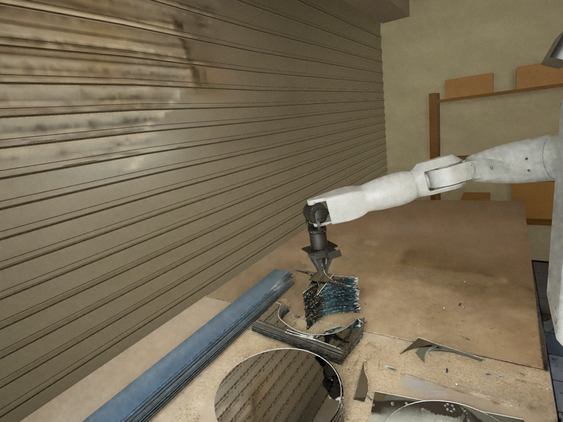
| the mirror scrap located at (363, 377) distance from viewpoint (cm) | 92.8 |
| pixel (229, 379) camera distance (cm) | 89.3 |
| pixel (455, 177) range from camera (cm) | 102.0 |
